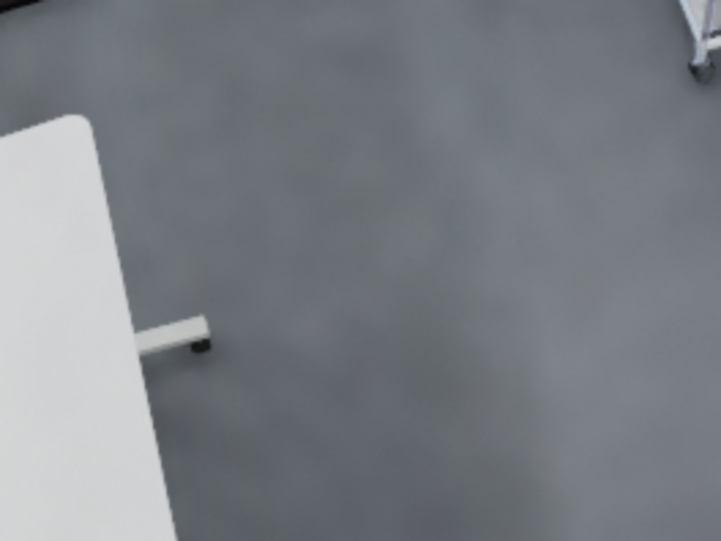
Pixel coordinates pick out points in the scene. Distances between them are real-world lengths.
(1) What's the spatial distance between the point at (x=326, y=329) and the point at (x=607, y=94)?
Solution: 0.8 metres.
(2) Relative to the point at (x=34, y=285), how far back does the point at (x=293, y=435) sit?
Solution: 0.7 metres.
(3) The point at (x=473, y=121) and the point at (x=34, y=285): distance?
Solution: 1.2 metres.
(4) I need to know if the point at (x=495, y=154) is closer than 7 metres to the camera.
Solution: Yes.
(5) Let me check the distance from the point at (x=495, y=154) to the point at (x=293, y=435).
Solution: 0.7 metres.
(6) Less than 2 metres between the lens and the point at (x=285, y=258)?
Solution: No.
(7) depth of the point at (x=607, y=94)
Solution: 4.1 metres.
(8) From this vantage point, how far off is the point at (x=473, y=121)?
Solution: 4.1 metres.
